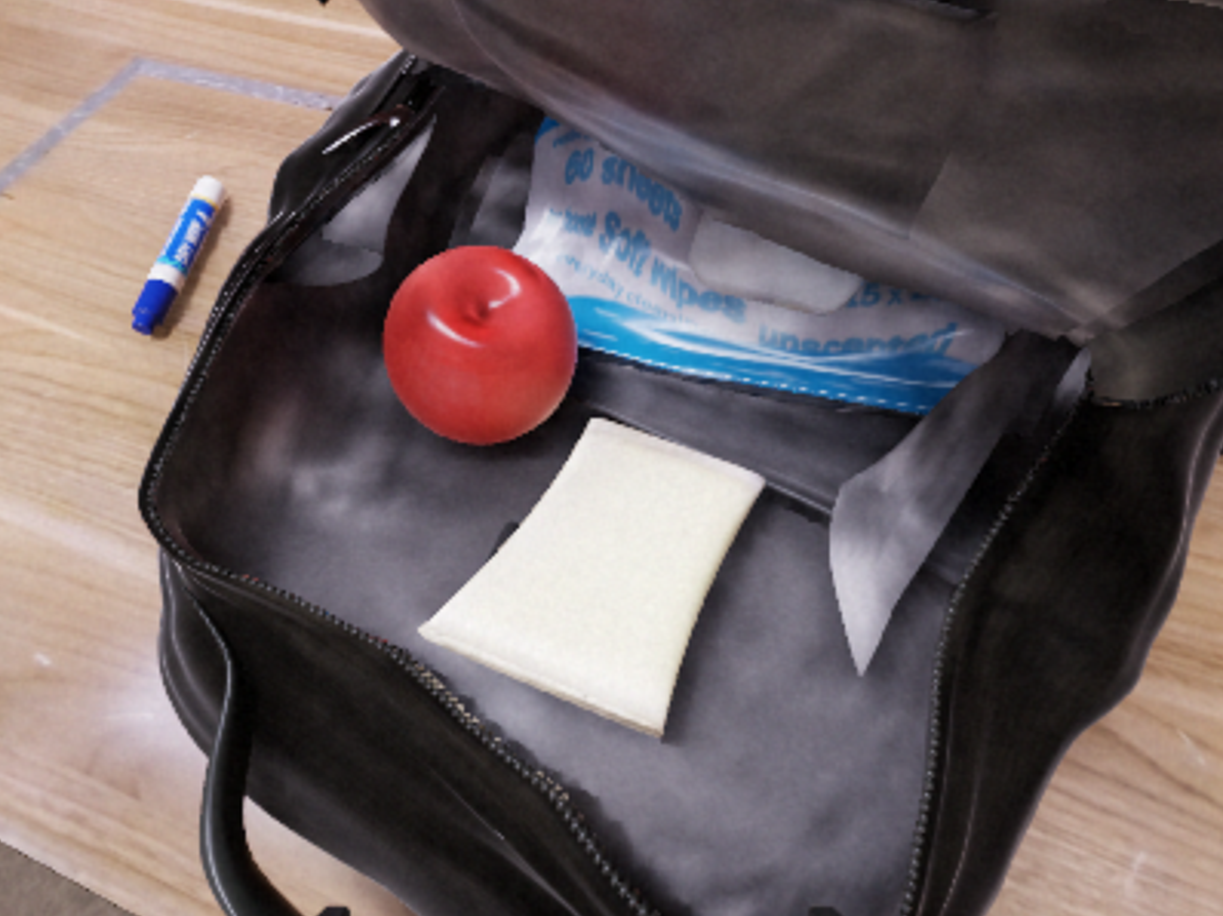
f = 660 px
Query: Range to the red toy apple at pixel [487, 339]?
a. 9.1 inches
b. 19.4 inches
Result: a
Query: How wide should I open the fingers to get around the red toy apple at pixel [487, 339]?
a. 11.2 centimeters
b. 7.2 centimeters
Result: b
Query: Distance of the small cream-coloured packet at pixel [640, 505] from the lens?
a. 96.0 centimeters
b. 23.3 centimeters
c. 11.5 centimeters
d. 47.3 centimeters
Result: b
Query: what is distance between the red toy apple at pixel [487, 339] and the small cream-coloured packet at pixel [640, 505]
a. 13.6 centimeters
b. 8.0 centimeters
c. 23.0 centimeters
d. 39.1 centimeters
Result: b
